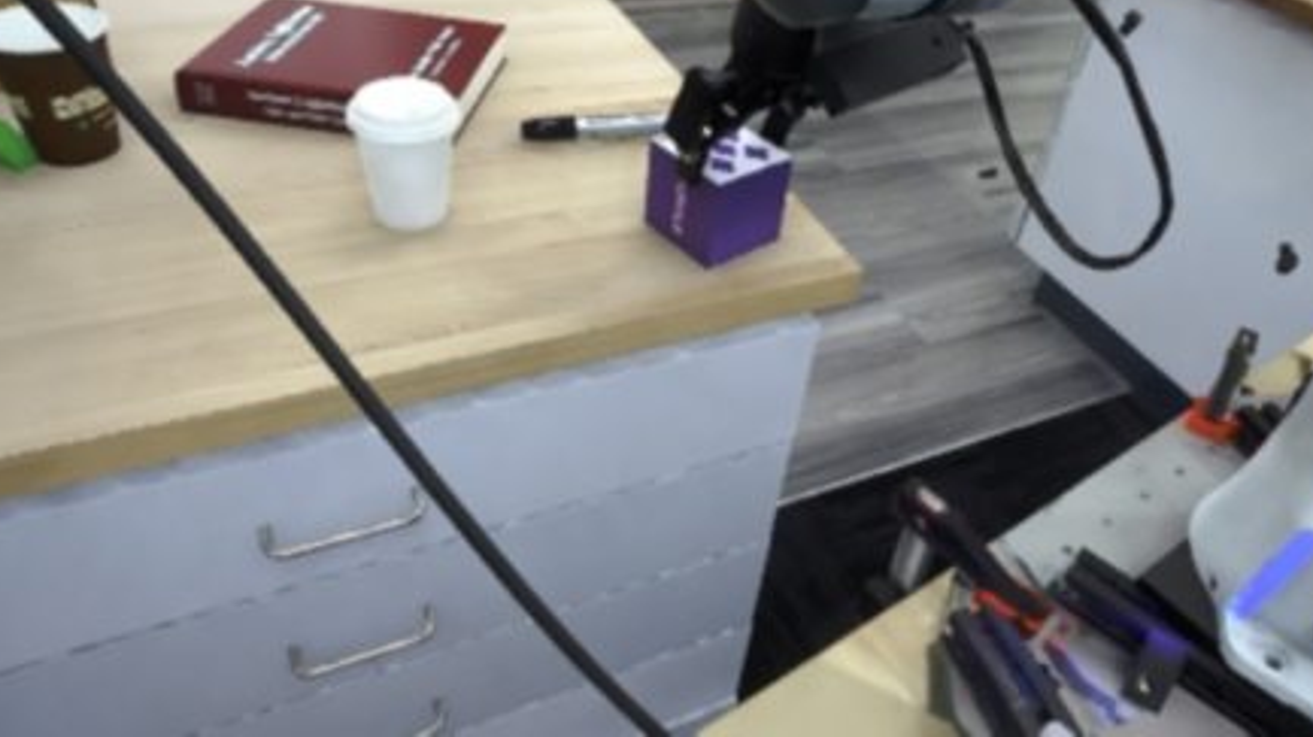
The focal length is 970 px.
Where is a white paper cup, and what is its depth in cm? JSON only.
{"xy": [410, 204], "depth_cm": 75.1}
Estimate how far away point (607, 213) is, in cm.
82.0
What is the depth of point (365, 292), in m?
0.70
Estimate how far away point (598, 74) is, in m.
1.03
